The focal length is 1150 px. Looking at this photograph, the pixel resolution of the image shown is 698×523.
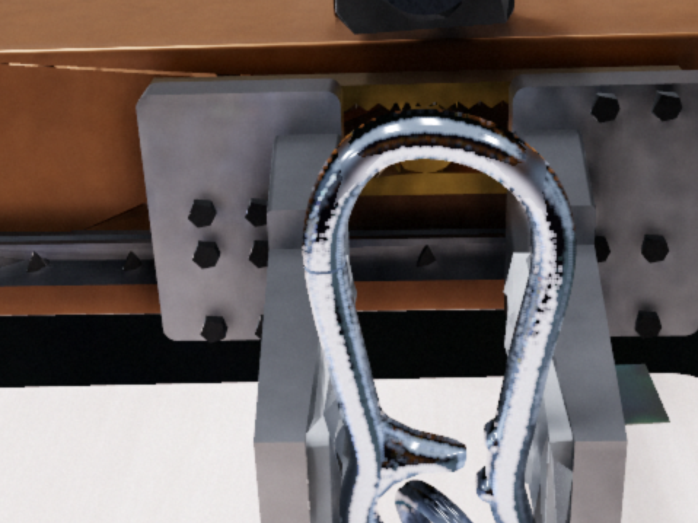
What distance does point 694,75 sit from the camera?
15.4 cm

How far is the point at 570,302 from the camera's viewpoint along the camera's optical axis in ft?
0.393

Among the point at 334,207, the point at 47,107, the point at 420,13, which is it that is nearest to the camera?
the point at 334,207

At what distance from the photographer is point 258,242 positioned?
162mm

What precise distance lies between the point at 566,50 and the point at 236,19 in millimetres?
51

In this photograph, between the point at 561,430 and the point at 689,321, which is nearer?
the point at 561,430

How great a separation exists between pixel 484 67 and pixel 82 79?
0.059m

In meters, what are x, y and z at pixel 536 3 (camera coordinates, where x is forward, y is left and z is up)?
(0.182, -0.030, 0.041)

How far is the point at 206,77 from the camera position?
16.7 cm

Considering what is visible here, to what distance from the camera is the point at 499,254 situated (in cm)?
17.4

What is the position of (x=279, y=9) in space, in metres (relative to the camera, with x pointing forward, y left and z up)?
(0.185, 0.011, 0.040)

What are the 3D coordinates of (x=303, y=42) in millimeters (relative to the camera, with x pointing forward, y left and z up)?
(165, 6, 31)

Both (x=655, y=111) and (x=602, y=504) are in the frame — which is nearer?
(x=602, y=504)

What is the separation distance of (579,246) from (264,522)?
2.03 inches

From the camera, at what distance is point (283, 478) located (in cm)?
10.0

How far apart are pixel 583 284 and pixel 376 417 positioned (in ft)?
0.113

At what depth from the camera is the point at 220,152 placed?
158 mm

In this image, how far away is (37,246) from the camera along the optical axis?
0.175 m

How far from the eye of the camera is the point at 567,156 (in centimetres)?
14.5

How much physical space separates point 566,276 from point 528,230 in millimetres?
43

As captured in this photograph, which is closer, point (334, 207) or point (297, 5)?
point (334, 207)

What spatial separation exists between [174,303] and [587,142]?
0.207 ft

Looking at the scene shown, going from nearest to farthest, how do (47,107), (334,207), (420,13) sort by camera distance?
(334,207)
(420,13)
(47,107)
